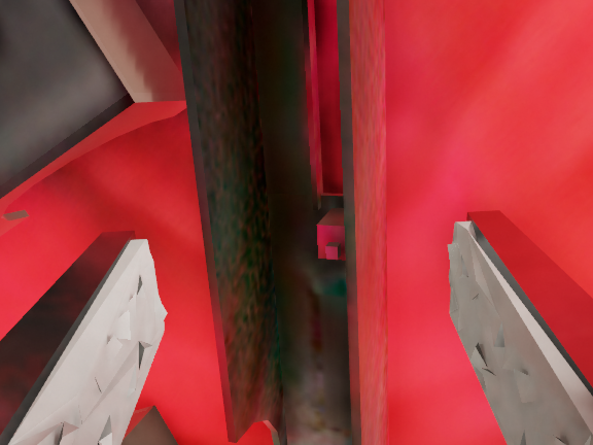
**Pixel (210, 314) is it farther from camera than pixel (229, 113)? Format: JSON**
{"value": true}

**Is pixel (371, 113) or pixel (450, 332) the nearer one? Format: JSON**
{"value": "pixel (371, 113)"}

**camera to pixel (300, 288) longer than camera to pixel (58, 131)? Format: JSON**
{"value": true}

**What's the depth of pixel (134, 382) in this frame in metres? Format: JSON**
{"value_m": 0.063}

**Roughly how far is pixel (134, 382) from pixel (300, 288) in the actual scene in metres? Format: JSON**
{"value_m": 0.048}

